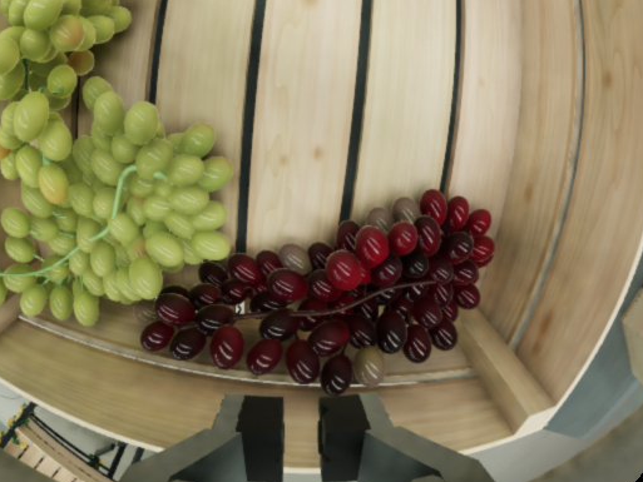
Tell me whether point (414, 182) sits left of the fingers. Answer yes or no.
no
Which gripper-frame move puts the fingers right at point (460, 279)?
11.2 centimetres to the right, then 0.7 centimetres up, then 11.4 centimetres forward
How far is it, along the gripper's heading, from the fingertips to point (414, 182)?
approximately 13.4 centimetres
Which way, up or down in the wrist camera picture, should the jaws move so they point straight at point (414, 182)?
up
